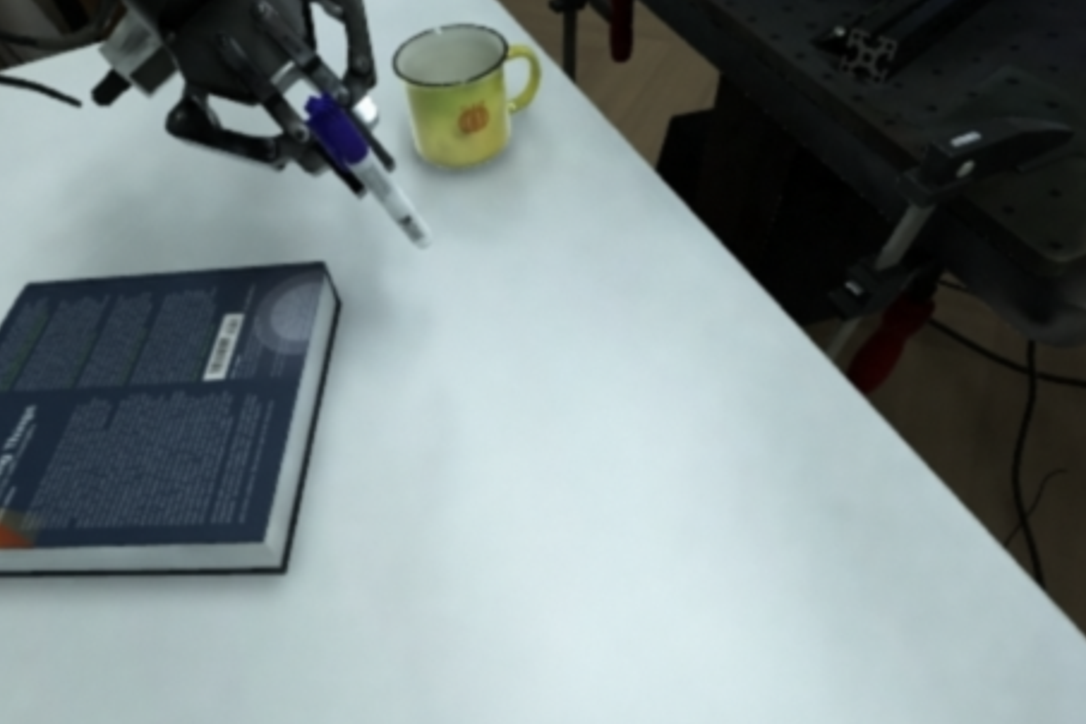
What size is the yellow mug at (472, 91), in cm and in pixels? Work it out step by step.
Actual span ≈ 12.5 cm
Edges: (407, 110), (541, 72)
Span in the image = sqrt((541 - 407)^2 + (110 - 72)^2) = 139 px
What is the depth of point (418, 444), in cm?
40.9
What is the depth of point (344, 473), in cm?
40.3
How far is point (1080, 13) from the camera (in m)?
0.442
